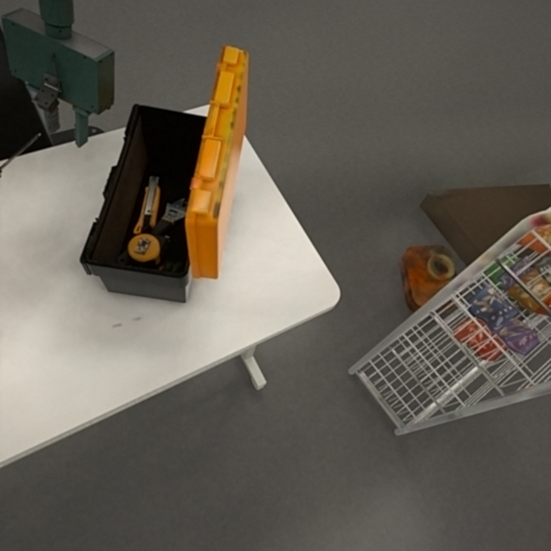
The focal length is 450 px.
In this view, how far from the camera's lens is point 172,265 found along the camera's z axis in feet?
2.948

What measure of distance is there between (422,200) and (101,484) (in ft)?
5.520

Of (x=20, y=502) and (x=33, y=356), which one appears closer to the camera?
(x=33, y=356)

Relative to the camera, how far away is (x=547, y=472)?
5.151 ft

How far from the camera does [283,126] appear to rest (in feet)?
6.955

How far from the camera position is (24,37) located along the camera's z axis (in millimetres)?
635

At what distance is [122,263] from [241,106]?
14.70 inches

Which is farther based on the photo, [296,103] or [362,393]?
[296,103]

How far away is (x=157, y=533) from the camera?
1.336 m

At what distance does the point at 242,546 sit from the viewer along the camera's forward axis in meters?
1.350

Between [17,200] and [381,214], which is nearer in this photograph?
[17,200]

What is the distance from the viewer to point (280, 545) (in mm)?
1364

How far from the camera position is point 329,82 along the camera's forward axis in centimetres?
229.7

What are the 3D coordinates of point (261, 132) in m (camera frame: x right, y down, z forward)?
(-0.063, -0.666, 2.086)

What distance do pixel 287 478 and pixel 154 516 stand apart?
0.421 m

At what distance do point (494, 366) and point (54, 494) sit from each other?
157.9cm

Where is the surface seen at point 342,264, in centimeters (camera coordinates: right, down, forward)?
(27.2, -4.7, 183.1)

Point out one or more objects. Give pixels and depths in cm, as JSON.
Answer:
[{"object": "yellow tape measure", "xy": [149, 249], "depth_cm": 85.4}, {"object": "utility knife", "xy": [151, 196], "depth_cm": 94.3}]
